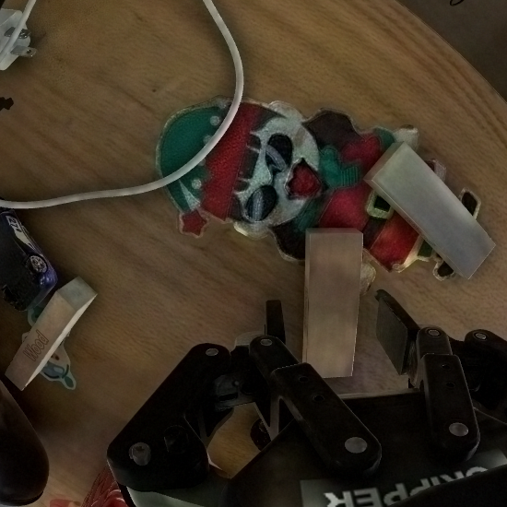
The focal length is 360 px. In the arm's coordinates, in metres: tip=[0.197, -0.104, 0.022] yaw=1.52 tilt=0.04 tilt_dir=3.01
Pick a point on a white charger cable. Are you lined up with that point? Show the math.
White charger cable: at (216, 139)
Where the gripper would land: (324, 305)
Gap right in the image: about -0.052 m
Gap up in the image: about 0.082 m
Image right, in the arm's axes = (cos(yaw), sin(yaw)) = (cos(1.52), sin(1.52)) = (0.051, 0.999)
Image up, in the arm's axes = (-sin(yaw), cos(yaw)) = (-0.999, 0.051)
Move = gap right * image right + gap up * image up = -0.052 * (0.051, 0.999) + 0.082 * (-0.999, 0.051) = (-0.085, -0.048) m
Target = tip + move = (0.197, -0.104) + (-0.085, -0.048) = (0.112, -0.152) m
Distance to move = sqrt((-0.085)^2 + (-0.048)^2) = 0.098 m
Lined up (within 0.02 m)? 0.098 >= 0.02, so no
